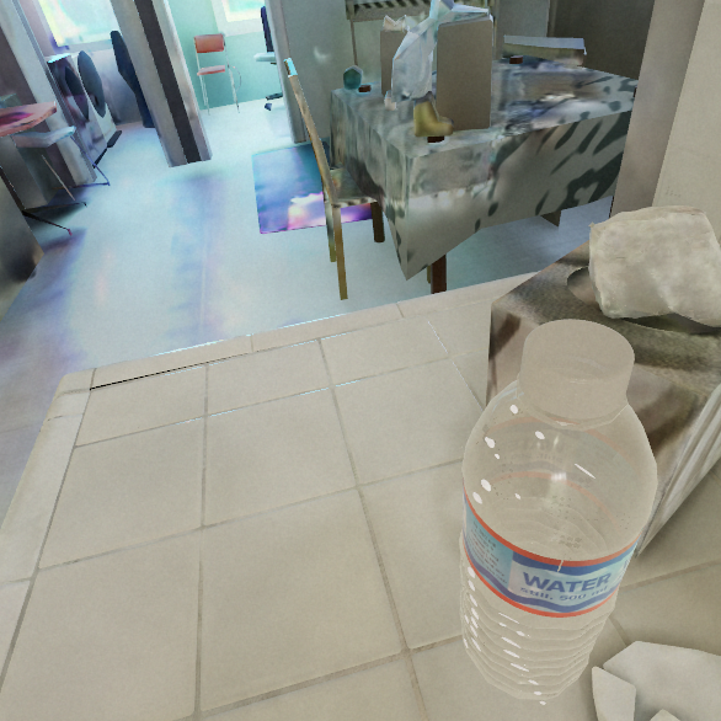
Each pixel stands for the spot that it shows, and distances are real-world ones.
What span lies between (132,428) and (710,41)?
58.1 cm

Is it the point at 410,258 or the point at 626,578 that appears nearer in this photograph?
the point at 626,578

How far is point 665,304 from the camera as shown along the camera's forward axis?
24.9cm

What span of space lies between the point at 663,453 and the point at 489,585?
115 mm

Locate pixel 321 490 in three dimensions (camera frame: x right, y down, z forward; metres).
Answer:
(-0.028, 0.092, 0.354)

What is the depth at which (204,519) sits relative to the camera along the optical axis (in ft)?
1.135

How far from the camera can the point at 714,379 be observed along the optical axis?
0.705ft

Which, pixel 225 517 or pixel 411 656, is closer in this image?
pixel 411 656

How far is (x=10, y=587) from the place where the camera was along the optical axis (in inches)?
12.62

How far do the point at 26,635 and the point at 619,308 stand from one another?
0.384 meters

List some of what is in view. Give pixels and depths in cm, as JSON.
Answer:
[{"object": "clear water bottle", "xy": [535, 473], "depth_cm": 14.7}]

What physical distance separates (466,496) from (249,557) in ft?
0.638

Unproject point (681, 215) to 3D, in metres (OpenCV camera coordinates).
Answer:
(0.150, -0.068, 0.235)

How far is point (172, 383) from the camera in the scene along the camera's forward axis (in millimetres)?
468

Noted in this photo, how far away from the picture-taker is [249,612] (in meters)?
0.292

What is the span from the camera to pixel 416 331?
486mm

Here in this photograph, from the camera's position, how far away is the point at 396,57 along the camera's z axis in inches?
57.62

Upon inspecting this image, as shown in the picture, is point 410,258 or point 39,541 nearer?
point 39,541
